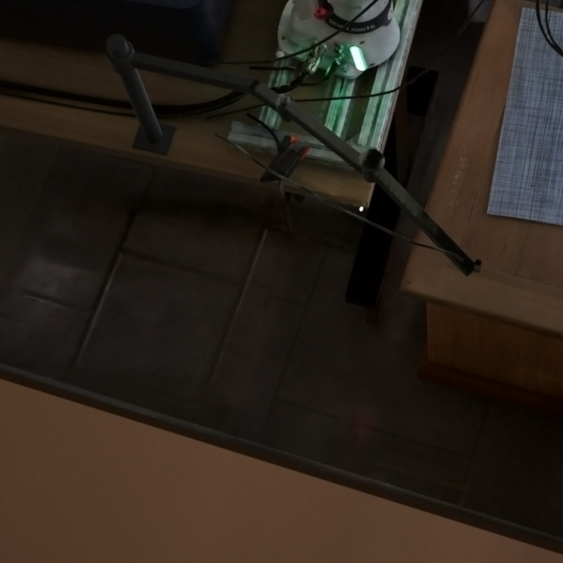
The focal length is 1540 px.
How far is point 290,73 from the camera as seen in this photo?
2.86m

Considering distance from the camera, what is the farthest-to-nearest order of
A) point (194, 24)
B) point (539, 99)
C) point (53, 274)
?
point (53, 274)
point (539, 99)
point (194, 24)

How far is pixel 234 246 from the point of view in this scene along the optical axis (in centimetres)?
359.1

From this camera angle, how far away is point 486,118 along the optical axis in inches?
115.79

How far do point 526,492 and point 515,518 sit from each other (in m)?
0.06

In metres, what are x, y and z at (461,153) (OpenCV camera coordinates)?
(0.340, -0.242, 2.920)

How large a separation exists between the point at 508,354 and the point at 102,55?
998mm

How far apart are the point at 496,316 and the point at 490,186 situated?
0.26 m

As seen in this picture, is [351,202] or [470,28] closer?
[351,202]

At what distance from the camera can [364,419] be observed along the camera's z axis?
3414mm

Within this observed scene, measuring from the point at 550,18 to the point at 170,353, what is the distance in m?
1.15

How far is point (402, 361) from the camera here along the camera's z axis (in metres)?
3.45

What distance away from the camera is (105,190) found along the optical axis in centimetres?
367.5

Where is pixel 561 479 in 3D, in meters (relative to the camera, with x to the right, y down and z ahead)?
(0.603, 0.427, 3.324)

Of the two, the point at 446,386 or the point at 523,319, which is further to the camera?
the point at 446,386

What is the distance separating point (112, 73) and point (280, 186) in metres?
0.42

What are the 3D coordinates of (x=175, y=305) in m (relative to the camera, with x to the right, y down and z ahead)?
(-0.243, 0.055, 3.553)

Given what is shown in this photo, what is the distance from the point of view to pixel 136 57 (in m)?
2.58

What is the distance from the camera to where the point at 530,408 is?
10.904ft

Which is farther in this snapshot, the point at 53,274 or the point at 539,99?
the point at 53,274

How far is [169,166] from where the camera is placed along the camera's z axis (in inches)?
113.63

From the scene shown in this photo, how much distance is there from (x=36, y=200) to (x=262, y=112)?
3.330 feet

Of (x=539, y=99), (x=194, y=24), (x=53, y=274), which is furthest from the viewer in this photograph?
(x=53, y=274)
